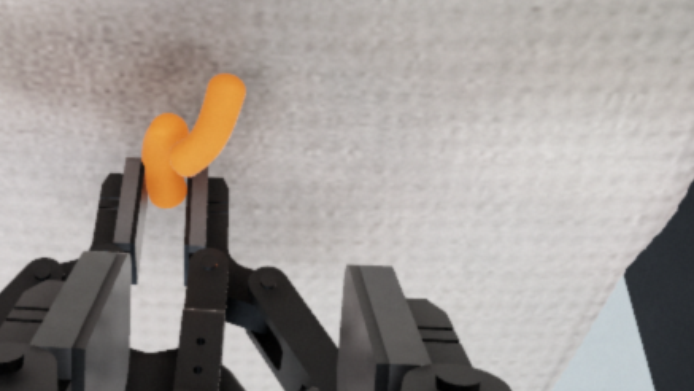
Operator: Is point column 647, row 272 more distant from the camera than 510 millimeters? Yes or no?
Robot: yes
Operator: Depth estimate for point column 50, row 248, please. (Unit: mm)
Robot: That's 401 millimeters.
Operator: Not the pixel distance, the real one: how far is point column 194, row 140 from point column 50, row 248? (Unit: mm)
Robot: Roughly 121 millimeters in a straight line.
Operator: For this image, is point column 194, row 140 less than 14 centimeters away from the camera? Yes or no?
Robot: no
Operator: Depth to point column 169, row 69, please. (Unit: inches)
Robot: Roughly 13.0 inches.
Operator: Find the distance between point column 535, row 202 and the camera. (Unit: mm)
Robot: Roughly 391 millimeters from the viewpoint.
